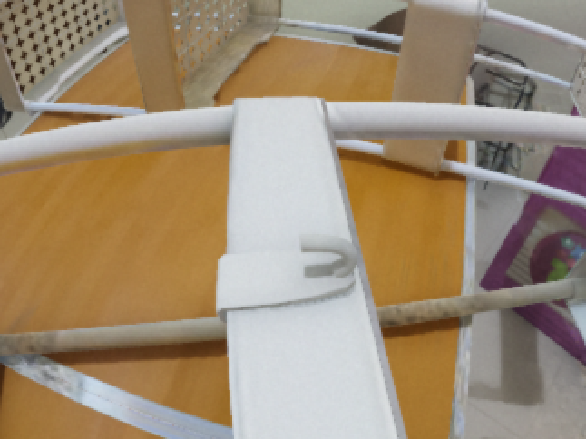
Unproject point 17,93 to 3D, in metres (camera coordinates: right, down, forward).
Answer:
(-0.404, -0.188, 0.510)

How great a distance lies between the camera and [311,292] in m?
0.102

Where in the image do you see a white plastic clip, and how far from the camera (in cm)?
(302,278), 10.5 cm

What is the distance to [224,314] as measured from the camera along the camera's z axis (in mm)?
103

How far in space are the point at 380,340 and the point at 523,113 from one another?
14.1 centimetres

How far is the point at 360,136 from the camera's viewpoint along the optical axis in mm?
174

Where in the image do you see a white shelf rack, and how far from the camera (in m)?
(439, 71), 0.341 m

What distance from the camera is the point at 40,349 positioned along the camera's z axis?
0.916ft

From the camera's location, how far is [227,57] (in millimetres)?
605

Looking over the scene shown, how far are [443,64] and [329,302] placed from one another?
0.995 ft

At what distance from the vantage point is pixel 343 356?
0.094 meters

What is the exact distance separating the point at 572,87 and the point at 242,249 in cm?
69.4

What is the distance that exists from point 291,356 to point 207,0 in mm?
567

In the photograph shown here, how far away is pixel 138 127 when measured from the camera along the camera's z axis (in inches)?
6.43

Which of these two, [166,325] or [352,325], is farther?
[166,325]

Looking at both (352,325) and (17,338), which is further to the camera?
(17,338)

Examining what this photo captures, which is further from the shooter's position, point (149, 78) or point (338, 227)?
point (149, 78)

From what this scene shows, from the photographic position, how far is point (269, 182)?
13.4 cm

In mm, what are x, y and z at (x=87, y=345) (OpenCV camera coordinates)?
(-156, 88, 282)
